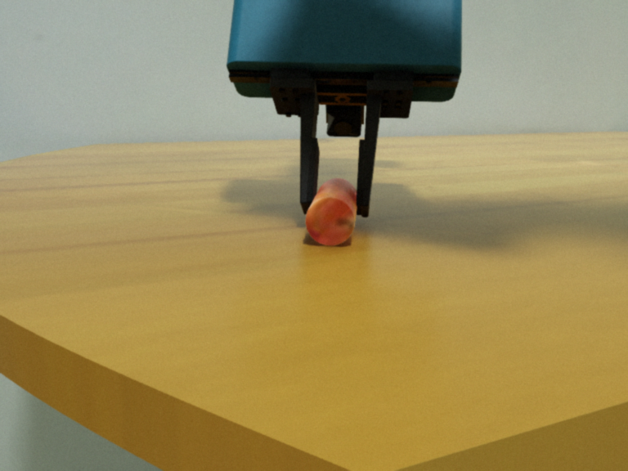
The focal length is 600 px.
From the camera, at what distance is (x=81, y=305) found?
0.742 ft

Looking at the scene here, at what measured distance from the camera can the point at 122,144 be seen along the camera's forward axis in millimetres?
847

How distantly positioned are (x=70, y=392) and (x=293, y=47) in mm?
243

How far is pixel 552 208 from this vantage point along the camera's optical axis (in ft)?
1.41

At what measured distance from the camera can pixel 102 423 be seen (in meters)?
0.18

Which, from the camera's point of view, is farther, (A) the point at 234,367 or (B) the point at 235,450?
(A) the point at 234,367

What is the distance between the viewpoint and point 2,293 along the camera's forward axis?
23.7 cm

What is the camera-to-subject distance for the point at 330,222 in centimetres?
31.2

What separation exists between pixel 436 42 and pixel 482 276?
0.515ft

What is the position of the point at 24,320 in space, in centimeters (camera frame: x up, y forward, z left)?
(-3.0, 21.1, 10.2)

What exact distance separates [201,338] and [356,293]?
0.07 meters

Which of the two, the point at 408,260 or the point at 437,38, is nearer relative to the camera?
the point at 408,260

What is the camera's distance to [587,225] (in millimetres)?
376

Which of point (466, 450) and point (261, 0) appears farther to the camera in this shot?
point (261, 0)

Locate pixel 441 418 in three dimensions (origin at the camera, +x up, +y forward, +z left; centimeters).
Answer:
(-4.6, 15.2, -3.3)

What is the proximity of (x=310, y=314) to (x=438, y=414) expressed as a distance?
76 mm

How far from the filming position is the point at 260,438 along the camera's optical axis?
145mm

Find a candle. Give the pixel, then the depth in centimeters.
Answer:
(328, 215), 31.1 centimeters
